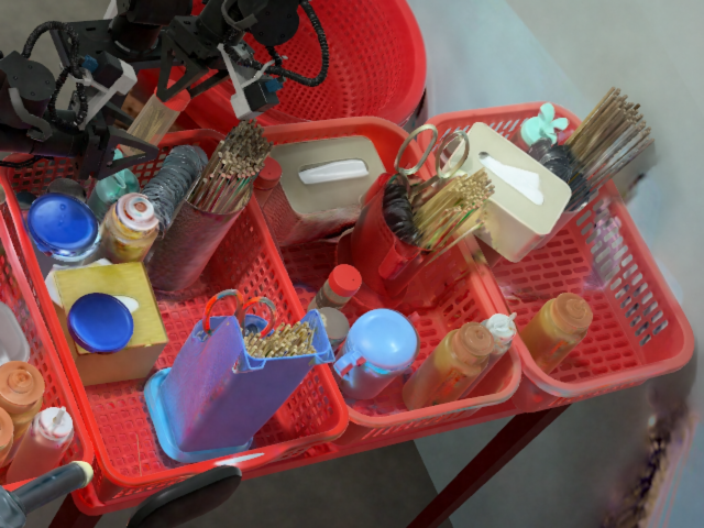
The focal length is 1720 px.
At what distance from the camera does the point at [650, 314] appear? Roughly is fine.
2.5 m

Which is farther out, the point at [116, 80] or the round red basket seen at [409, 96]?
the round red basket seen at [409, 96]

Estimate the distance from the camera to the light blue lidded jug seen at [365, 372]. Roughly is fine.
2.2 m

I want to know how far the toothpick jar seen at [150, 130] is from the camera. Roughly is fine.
2.1 m

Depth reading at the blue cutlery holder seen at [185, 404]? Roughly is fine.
2.1 m

